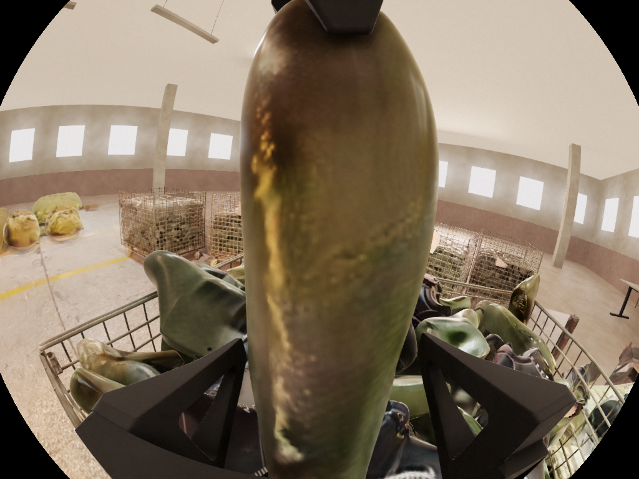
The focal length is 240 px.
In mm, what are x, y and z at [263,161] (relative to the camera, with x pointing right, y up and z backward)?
(-19, 26, -75)

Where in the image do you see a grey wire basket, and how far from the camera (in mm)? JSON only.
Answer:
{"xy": [141, 300], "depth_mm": 351}

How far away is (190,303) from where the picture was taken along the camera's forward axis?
1.002ft

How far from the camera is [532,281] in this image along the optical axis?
0.516 m

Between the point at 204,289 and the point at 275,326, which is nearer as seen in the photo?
the point at 275,326

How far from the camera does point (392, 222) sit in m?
0.066

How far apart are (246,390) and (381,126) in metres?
0.306

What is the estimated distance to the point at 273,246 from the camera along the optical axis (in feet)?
0.235

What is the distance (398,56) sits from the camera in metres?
0.062

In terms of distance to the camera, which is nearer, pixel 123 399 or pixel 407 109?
pixel 123 399

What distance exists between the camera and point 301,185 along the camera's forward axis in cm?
6.9

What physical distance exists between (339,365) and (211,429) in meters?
0.073

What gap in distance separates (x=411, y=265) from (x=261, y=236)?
4.8 centimetres

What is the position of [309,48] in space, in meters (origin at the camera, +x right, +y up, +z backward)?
(-0.003, 0.064, -0.062)

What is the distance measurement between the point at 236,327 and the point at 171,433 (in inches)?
10.82

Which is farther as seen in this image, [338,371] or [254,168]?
[254,168]

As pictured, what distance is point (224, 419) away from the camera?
7.8 centimetres

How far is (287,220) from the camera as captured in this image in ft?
0.229
